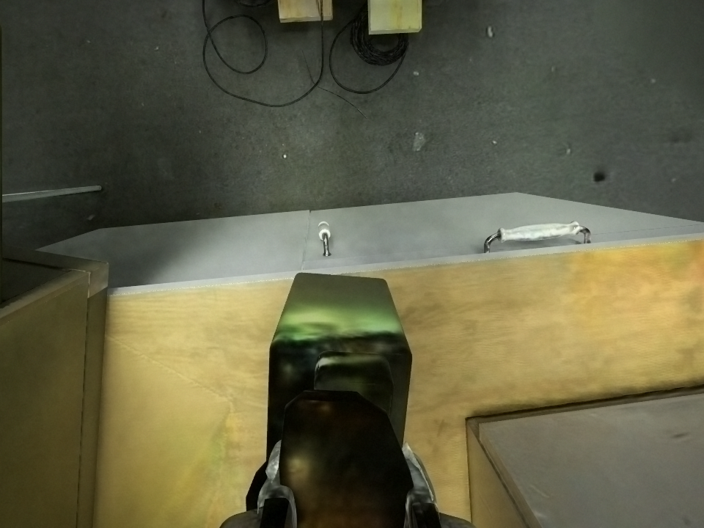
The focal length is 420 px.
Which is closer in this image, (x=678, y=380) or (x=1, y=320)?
(x=1, y=320)

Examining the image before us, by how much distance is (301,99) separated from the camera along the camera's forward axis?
1234 millimetres

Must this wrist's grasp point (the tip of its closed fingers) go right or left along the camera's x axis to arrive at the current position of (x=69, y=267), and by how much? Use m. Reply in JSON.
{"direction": "left", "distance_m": 0.265}

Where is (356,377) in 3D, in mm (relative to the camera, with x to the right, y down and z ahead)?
(1, 36, 134)

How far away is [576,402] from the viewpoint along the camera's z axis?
0.51 metres

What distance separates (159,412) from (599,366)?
0.51 m

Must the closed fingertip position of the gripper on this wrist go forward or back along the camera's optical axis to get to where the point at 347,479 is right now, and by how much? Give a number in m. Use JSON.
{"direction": "back", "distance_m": 0.025}

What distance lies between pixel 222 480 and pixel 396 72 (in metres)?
1.15

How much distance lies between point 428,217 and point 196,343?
1.977ft

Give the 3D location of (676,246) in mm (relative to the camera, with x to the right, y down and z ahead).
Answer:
(350, -20, 468)

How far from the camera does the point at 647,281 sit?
476 millimetres

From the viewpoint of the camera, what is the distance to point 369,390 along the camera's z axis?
0.436ft

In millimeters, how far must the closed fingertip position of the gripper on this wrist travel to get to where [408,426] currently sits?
368

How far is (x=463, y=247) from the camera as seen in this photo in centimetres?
60.8

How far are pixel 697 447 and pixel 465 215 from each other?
0.58 meters

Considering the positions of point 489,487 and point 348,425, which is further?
point 489,487

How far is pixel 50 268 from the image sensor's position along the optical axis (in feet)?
1.24

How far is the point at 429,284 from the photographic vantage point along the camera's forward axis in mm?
456

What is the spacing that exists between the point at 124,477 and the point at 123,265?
327 millimetres

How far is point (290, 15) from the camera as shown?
106.7 centimetres

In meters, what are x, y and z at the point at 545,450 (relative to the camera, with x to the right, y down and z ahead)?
(0.181, 0.176, 0.402)

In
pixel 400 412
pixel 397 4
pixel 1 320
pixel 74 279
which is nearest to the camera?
pixel 400 412

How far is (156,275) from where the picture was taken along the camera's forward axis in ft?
1.94

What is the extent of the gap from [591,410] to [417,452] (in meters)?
0.20

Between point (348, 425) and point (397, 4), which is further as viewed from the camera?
point (397, 4)

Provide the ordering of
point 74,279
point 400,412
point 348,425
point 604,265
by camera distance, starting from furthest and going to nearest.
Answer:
point 604,265 → point 74,279 → point 400,412 → point 348,425

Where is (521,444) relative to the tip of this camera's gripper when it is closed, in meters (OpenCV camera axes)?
(0.165, 0.096, 0.260)
